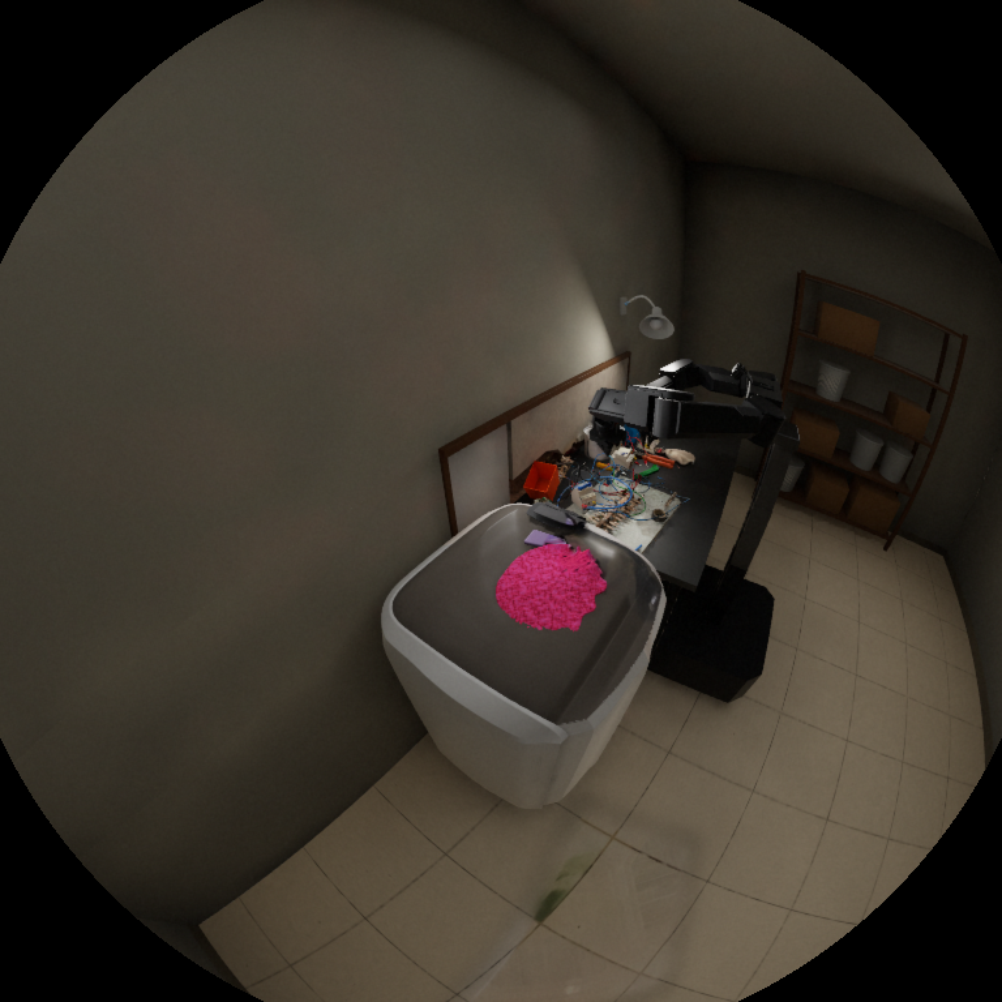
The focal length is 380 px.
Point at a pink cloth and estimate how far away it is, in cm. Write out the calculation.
Pixel: (562, 585)
Endpoints: (497, 584), (605, 589)
Apparent size = √((605 - 497)² + (589 - 584)²) = 108 px
True size ≈ 23.7 cm
Depth = focal length · true size / apparent size = 380 · 23.7 / 108 = 83.4 cm
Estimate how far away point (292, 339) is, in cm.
55.4
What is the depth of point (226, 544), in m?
0.564
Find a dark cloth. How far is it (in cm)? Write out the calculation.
Pixel: (540, 509)
Endpoints: (531, 506), (583, 528)
Apparent size = √((583 - 531)² + (528 - 506)²) = 56 px
True size ≈ 15.9 cm
Depth = focal length · true size / apparent size = 380 · 15.9 / 56 = 107.9 cm
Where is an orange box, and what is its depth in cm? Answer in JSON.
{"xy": [547, 472], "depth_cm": 135.3}
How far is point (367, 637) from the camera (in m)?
0.948
